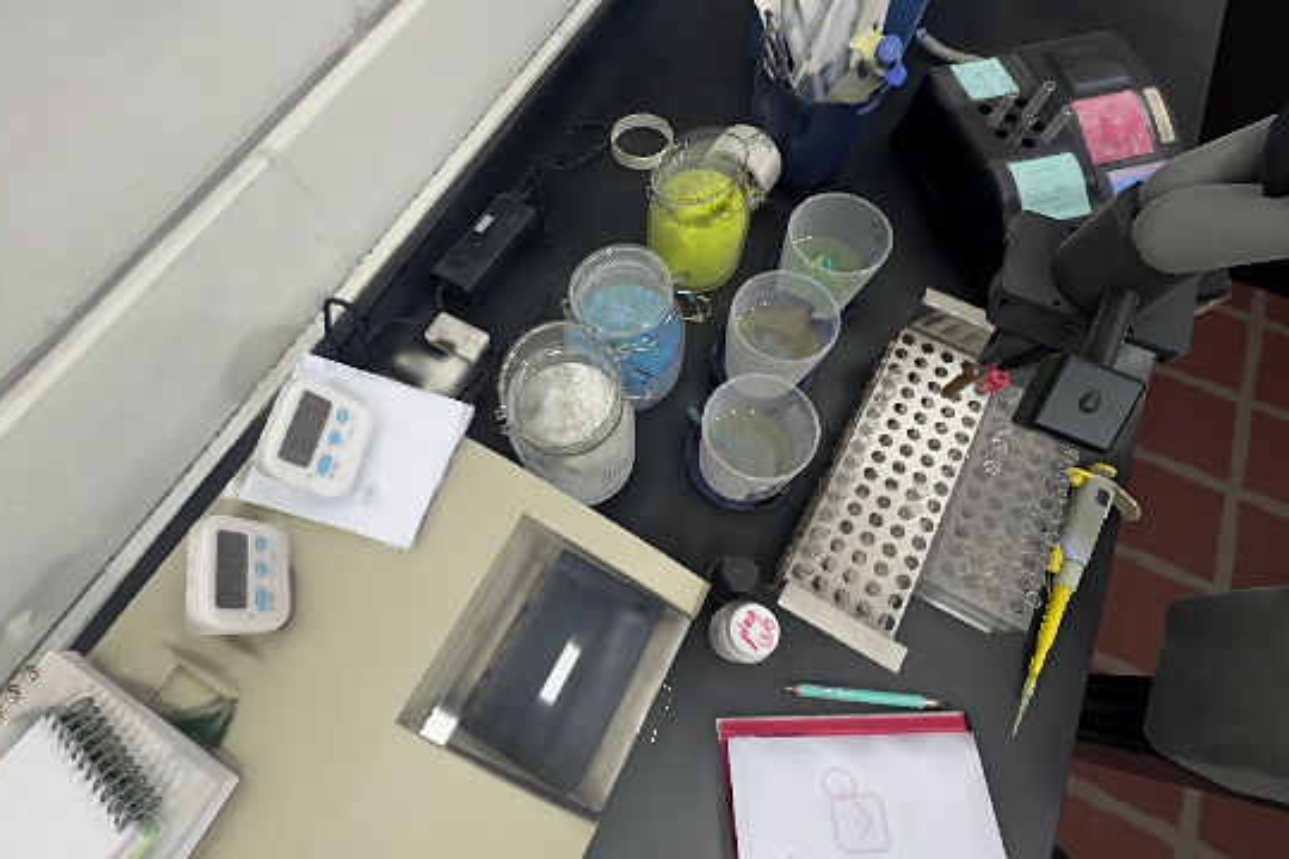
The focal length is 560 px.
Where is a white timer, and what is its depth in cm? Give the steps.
Pixel: (301, 447)
Edge pixels: (295, 486), (336, 390)
Apparent size = √((336 − 295)² + (486 − 390)²) = 104 px
Real size ≈ 6.5 cm
Depth = focal length × real size / apparent size = 560 × 6.5 / 104 = 35.0 cm
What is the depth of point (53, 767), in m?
0.287
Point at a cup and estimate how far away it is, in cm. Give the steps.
Pixel: (769, 337)
Edge pixels: (728, 322), (839, 330)
Apparent size = √((839 − 728)² + (330 − 322)²) = 111 px
Real size ≈ 10.3 cm
Depth = focal length × real size / apparent size = 560 × 10.3 / 111 = 52.0 cm
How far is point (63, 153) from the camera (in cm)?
32.7
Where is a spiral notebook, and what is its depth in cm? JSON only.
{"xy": [34, 805], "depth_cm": 28.1}
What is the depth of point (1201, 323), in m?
1.648
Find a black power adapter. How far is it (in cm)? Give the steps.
Pixel: (464, 270)
Edge pixels: (450, 290), (523, 203)
Apparent size = √((523 − 450)² + (290 − 203)²) = 114 px
Real size ≈ 13.7 cm
Depth = focal length × real size / apparent size = 560 × 13.7 / 114 = 67.3 cm
